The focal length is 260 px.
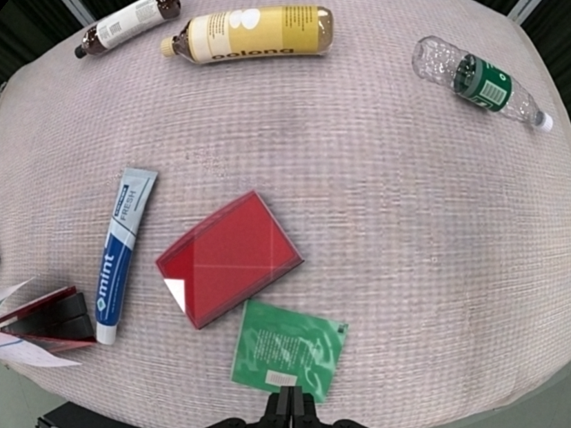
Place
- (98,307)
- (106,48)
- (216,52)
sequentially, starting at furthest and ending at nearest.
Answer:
(106,48), (216,52), (98,307)

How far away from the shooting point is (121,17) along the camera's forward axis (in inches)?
10.07

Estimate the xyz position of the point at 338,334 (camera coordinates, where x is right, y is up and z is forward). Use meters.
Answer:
(0.049, -0.112, 0.216)

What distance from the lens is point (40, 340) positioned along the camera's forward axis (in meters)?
0.156

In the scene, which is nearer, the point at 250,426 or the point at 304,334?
the point at 250,426

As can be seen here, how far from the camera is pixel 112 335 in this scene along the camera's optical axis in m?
0.210

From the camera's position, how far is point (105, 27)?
25.7 centimetres

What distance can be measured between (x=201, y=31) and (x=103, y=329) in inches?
13.19

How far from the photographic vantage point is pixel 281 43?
9.33 inches

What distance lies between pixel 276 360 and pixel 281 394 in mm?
94

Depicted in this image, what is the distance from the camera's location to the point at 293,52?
25.2 centimetres

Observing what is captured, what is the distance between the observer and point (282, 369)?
0.211m

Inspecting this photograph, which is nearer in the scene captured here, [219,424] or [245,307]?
[219,424]

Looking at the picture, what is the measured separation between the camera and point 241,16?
21.8 centimetres

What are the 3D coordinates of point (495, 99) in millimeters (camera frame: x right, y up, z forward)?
(247, 144, 212)

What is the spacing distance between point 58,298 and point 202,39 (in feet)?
1.219

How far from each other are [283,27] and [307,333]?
309 mm
